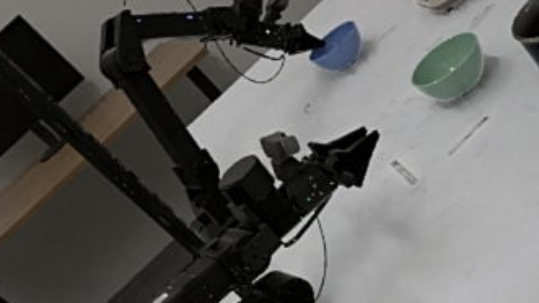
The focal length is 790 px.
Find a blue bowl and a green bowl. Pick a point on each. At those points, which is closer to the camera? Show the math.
Blue bowl: at (342, 44), depth ≈ 168.5 cm
Green bowl: at (443, 62), depth ≈ 136.2 cm
Compare the depths: 136.2 < 168.5
Answer: green bowl
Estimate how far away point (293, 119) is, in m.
1.74
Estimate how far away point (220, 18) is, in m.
1.65
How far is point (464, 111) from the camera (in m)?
1.27
